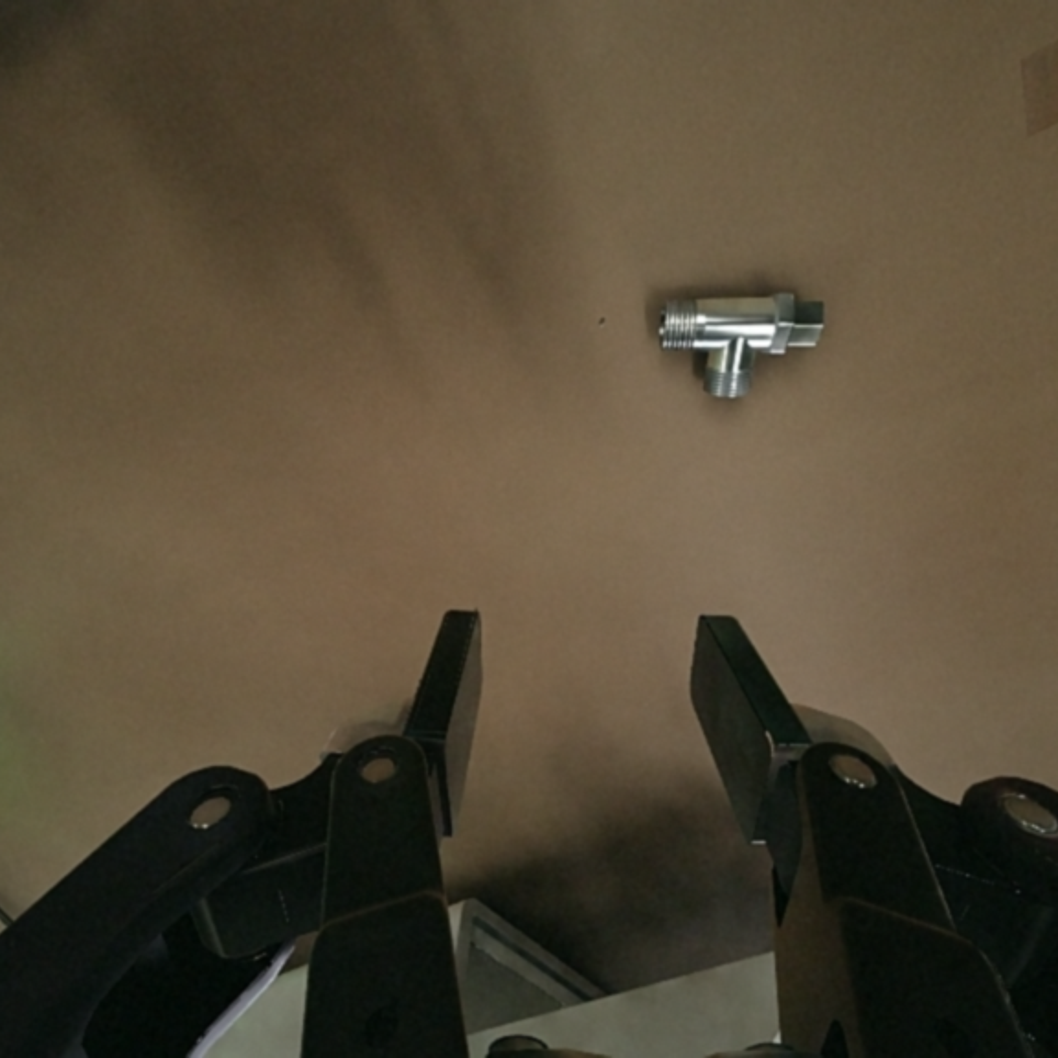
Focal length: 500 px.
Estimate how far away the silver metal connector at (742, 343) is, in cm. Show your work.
Physical span ≈ 3.6 cm
Edge pixels: (740, 297), (745, 393)
Span in pixels = √((745 - 740)² + (393 - 297)²) = 96 px
Distance = focal length × physical span / span in pixels = 500 × 3.6 / 96 = 18.8 cm
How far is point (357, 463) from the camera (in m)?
0.25
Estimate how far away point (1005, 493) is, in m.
0.23
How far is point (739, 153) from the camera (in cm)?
18.2
